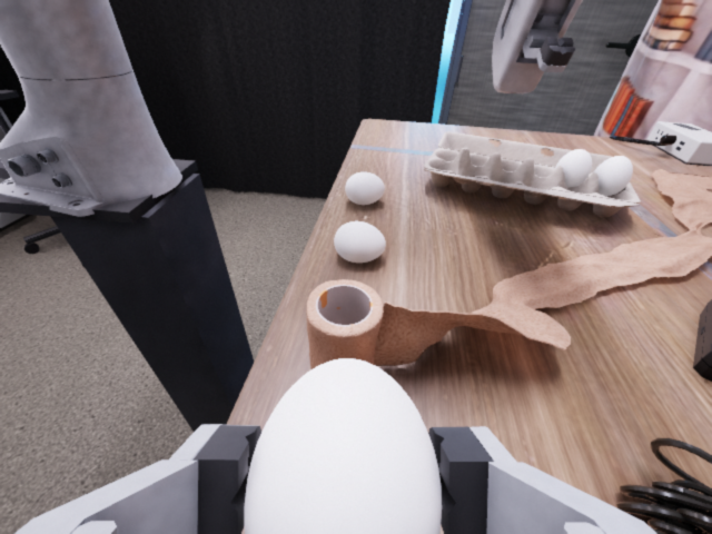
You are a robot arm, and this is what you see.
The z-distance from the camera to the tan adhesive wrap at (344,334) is 18 cm.
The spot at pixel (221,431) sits 8 cm from the camera.
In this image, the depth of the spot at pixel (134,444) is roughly 98 cm.
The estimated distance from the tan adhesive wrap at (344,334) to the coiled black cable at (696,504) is 19 cm.
